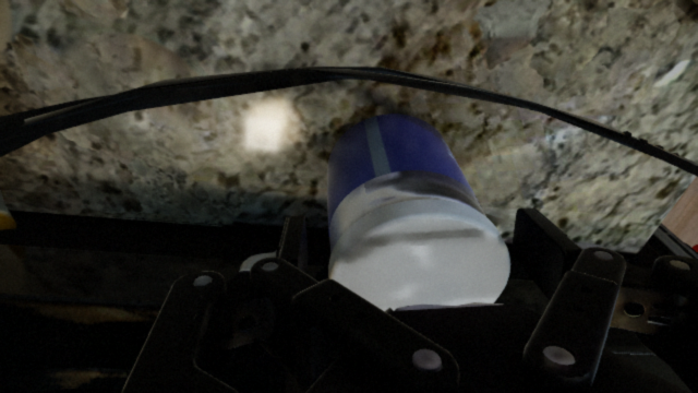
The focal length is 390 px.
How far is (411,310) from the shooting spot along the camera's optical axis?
0.328 feet

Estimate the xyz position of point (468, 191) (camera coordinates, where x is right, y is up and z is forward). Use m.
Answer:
(0.046, 0.002, 0.152)

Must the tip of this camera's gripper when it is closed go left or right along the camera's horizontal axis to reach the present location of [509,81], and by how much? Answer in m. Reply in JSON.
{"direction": "right", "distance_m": 0.051}

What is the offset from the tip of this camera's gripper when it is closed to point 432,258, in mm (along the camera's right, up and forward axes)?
(4, -10, -41)

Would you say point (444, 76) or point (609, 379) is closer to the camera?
point (609, 379)

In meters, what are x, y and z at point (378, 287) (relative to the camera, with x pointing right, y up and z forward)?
(0.011, -0.033, 0.143)

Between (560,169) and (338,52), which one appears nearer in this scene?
(338,52)

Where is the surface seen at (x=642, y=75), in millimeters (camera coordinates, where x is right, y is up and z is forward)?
(141, 58, 189)

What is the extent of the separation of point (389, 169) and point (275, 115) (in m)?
0.071

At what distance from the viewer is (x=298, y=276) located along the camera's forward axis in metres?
0.111

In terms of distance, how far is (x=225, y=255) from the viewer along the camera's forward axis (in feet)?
0.692

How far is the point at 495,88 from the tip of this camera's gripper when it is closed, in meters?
0.078

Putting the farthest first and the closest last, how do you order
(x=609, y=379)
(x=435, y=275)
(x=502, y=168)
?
(x=502, y=168), (x=435, y=275), (x=609, y=379)

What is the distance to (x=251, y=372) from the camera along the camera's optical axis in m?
0.212

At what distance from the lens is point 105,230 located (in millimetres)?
213

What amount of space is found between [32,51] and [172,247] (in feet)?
0.348

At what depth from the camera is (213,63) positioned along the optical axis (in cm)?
17.4

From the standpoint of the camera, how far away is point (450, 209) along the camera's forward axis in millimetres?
129

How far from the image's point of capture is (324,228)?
0.231m

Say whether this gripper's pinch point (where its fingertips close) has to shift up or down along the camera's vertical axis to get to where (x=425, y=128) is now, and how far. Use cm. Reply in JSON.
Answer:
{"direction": "up", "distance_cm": 4.3}

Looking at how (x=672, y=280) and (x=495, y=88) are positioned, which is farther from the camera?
(x=495, y=88)

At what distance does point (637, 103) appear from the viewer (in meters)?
0.197

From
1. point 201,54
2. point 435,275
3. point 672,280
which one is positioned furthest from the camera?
point 201,54

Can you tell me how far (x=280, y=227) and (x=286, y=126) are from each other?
0.064m

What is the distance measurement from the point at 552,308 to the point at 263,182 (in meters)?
0.155

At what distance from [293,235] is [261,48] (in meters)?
0.086

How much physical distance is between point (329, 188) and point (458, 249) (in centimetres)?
6.6
